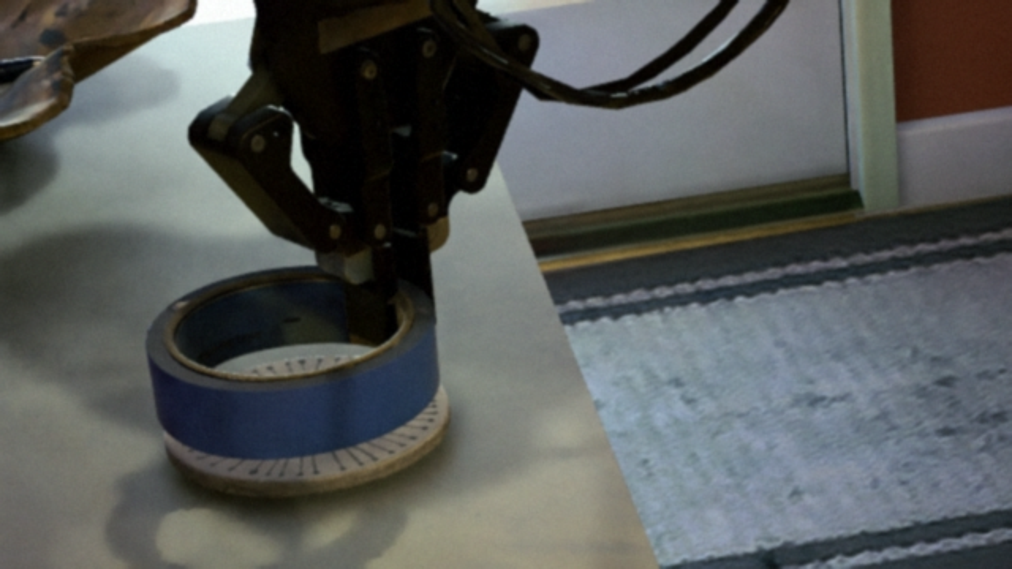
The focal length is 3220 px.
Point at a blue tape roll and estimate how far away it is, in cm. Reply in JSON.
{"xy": [192, 408], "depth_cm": 102.1}
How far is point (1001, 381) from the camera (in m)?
2.861
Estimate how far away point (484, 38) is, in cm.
87.6
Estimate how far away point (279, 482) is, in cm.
112.3
